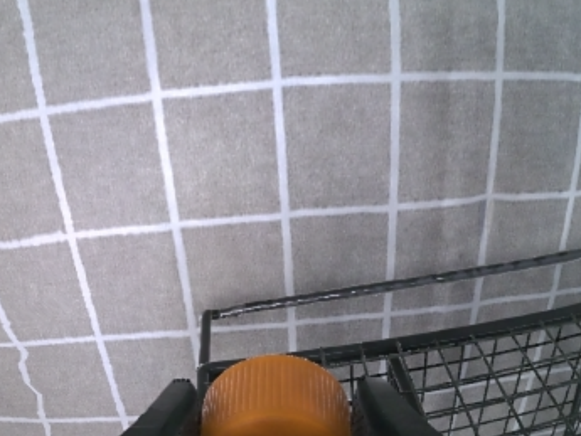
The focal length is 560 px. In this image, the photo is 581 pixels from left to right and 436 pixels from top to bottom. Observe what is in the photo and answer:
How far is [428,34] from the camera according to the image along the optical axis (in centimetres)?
17.5

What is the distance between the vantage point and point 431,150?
19.3 cm

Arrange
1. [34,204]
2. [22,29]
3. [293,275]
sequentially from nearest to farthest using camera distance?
1. [22,29]
2. [34,204]
3. [293,275]

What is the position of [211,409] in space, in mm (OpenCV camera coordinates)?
(-15, 37, 103)

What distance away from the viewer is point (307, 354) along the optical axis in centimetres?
17.4

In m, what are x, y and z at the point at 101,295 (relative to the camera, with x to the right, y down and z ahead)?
(-0.073, 0.030, 0.206)

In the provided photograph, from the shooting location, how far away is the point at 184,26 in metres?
0.17

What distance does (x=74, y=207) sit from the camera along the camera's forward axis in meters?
0.19

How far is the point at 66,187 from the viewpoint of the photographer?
0.18 m

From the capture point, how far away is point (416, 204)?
0.662 ft

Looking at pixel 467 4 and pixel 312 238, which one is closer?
pixel 467 4

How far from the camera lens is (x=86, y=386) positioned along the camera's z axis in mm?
225

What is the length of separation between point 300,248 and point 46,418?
0.476 ft

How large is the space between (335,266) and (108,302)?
89 mm

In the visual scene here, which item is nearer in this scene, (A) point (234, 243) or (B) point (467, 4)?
(B) point (467, 4)

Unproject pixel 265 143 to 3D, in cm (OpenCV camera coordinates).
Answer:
(-0.8, -2.5, 18.6)

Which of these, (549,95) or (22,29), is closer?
(22,29)

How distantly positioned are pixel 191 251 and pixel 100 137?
0.175 ft

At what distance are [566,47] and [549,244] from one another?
8.1 cm

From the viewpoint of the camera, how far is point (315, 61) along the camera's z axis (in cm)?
17.7

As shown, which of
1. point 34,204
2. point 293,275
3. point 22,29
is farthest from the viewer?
point 293,275

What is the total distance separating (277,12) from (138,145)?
0.06 meters

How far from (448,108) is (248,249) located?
0.09m
